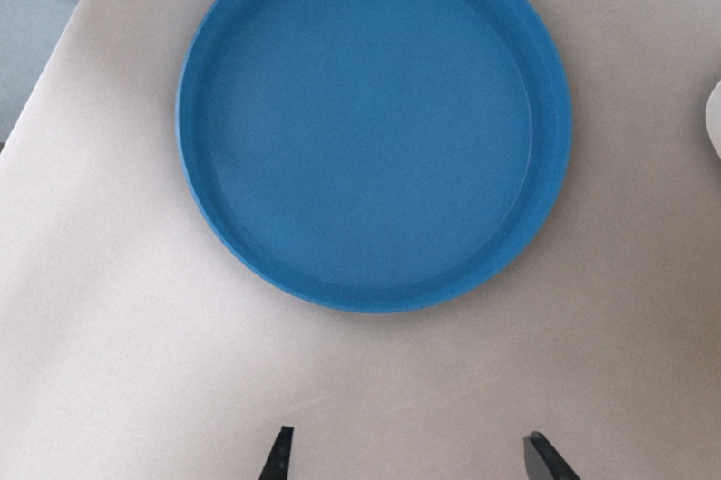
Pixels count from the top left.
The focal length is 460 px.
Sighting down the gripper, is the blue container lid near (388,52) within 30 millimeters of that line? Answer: no
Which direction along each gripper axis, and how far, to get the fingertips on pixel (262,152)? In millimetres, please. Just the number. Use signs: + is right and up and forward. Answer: (-43, 37, 84)
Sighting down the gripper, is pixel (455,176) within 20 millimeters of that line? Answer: no
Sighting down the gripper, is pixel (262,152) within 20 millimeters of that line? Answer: no
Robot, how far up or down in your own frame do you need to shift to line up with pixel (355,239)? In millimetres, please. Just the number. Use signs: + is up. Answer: 10
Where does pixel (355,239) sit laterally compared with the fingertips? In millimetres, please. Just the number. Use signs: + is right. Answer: -10
